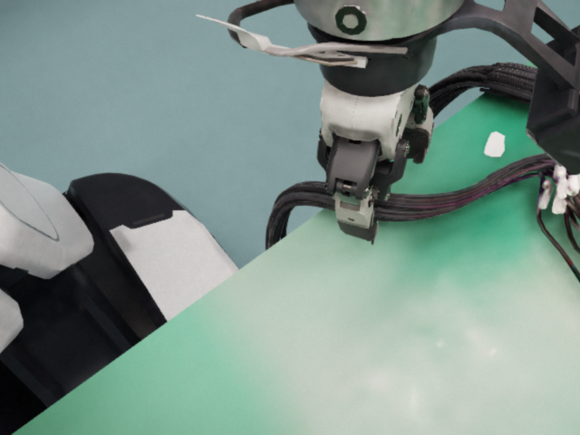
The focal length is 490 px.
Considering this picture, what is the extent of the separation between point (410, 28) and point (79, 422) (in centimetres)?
30.9

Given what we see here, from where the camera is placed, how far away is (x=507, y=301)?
32.7 cm

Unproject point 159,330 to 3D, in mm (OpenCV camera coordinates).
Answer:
(-94, 81, 347)

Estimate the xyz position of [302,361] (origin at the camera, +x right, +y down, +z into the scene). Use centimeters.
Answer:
(0.8, 9.5, 32.3)

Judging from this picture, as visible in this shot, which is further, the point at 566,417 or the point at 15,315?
the point at 15,315

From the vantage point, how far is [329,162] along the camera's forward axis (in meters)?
0.259

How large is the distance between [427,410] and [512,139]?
0.223 meters

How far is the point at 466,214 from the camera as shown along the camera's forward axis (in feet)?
1.198

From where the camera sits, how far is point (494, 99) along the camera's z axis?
16.51 inches

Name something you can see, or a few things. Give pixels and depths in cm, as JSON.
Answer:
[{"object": "small white scrap", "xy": [498, 146], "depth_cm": 39.1}]

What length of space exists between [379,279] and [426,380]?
0.073 metres

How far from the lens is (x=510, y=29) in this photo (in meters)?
0.211

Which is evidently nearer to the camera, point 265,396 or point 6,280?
point 265,396

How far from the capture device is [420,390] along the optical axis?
305 millimetres

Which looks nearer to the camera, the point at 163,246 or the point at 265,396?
the point at 265,396

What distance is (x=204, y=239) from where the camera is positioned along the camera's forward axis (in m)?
0.893

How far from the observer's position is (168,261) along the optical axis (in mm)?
851

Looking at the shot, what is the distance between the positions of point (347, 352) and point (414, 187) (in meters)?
0.140
